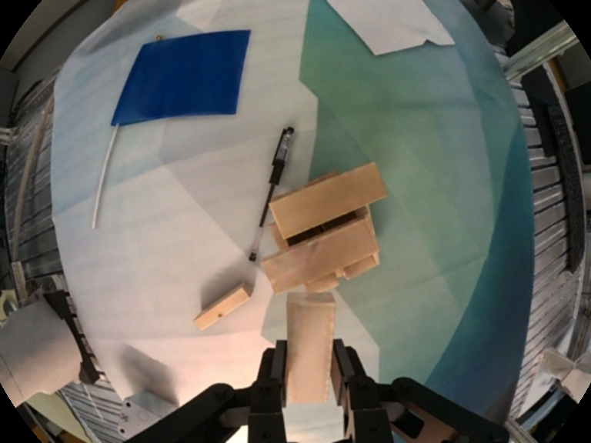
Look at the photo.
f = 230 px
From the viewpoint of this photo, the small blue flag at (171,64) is 23.5 centimeters away.
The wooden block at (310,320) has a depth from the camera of 11.1 centimeters.
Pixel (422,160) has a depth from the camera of 24.8 centimeters.
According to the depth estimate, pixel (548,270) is 25.8 centimeters from the camera.
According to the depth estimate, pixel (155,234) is 24.8 centimeters from the camera.
